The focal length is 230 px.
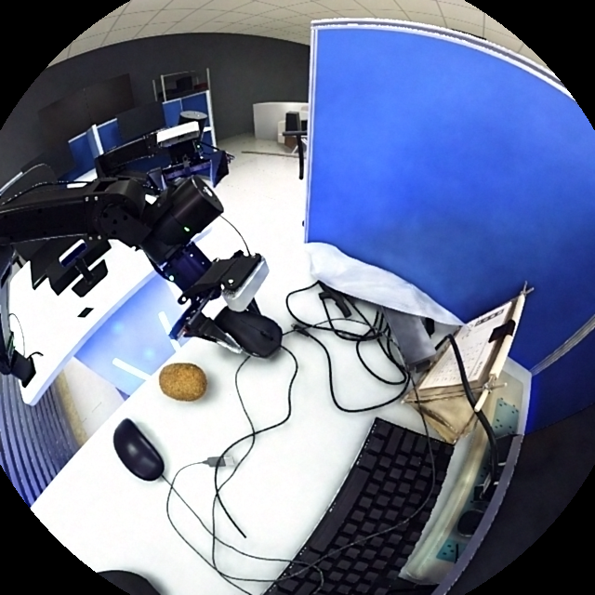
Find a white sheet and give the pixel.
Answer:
[330,271]

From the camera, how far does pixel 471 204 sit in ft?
0.828

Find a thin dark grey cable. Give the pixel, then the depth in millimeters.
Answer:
[212, 463], 237 millimeters

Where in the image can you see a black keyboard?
(385, 470)

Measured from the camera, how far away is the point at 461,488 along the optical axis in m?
0.183

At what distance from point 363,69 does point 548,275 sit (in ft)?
1.348

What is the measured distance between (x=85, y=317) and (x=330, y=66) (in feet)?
2.276

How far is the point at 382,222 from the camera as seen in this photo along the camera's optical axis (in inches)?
14.81

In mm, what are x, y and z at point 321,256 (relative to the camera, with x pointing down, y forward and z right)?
(-85, 478, 49)

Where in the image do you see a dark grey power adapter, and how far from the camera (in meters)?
(407, 340), 0.318 meters

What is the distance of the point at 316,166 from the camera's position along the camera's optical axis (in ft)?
1.262

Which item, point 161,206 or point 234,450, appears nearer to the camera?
point 161,206

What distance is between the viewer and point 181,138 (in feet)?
1.037

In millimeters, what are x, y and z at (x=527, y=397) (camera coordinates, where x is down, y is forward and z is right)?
(194, 268, 447)

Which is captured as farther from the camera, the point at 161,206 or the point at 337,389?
the point at 337,389

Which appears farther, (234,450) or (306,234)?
(306,234)

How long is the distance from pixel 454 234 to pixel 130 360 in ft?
3.163

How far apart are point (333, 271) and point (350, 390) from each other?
0.218 metres

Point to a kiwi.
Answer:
(191,388)

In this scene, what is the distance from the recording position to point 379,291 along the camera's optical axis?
0.381 meters

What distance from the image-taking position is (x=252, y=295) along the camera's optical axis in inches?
9.92

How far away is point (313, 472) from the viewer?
0.241 metres
